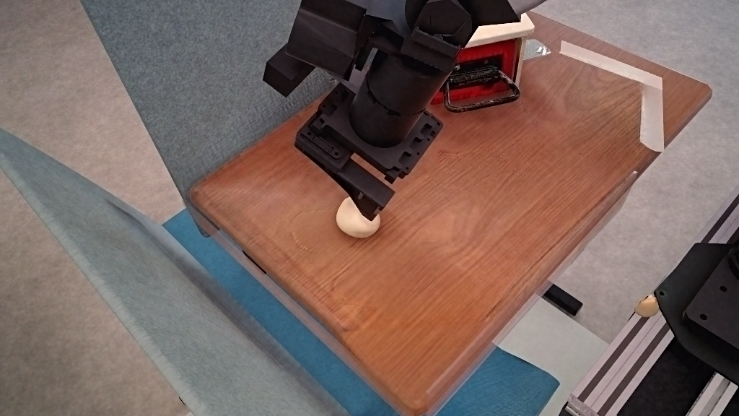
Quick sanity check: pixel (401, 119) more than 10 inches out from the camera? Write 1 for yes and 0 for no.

1

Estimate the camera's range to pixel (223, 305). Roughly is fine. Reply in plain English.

In this image, the depth of pixel (223, 305) is roughly 27 inches.

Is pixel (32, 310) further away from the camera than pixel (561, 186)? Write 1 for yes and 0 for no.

1

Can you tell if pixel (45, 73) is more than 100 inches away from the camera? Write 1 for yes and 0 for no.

0

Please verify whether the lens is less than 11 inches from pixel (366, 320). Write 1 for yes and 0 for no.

0

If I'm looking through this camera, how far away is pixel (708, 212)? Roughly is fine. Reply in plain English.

Pixel (708, 212) has a depth from the camera of 57 inches.

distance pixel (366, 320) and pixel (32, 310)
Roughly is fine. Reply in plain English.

Measured in 3D, the distance from pixel (366, 320) to pixel (32, 310) is 47 inches.

